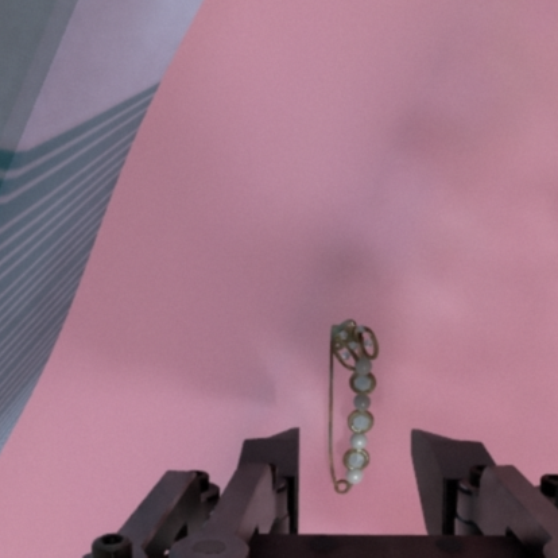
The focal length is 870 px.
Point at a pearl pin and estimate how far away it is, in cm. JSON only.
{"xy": [353, 333], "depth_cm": 24.1}
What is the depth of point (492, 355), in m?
0.250
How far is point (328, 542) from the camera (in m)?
0.138
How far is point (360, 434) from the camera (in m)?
0.249
